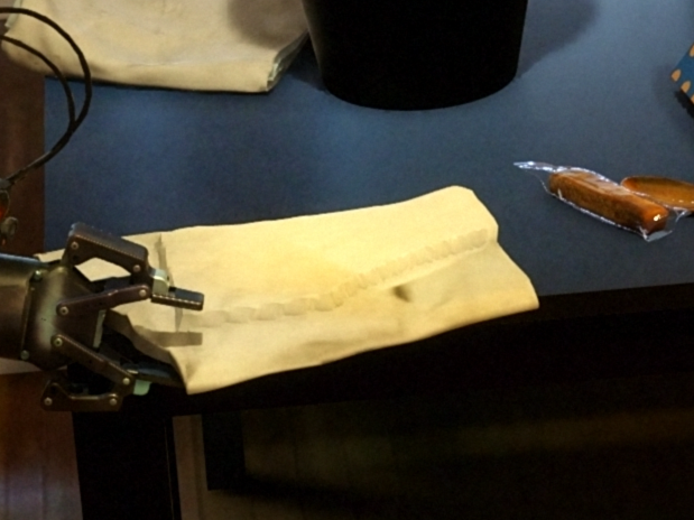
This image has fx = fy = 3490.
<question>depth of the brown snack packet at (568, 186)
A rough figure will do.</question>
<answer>9 feet</answer>
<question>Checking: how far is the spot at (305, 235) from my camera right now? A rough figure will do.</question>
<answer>9 feet</answer>
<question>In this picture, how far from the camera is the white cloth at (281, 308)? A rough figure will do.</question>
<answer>8 feet</answer>
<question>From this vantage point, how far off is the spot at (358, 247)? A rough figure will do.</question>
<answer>9 feet</answer>
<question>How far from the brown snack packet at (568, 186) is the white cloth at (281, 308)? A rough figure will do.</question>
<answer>1 foot</answer>
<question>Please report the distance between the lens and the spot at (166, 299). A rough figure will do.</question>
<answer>8 feet</answer>
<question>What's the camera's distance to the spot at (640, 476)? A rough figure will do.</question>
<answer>13 feet</answer>
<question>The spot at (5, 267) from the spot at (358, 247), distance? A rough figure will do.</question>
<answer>1 foot</answer>
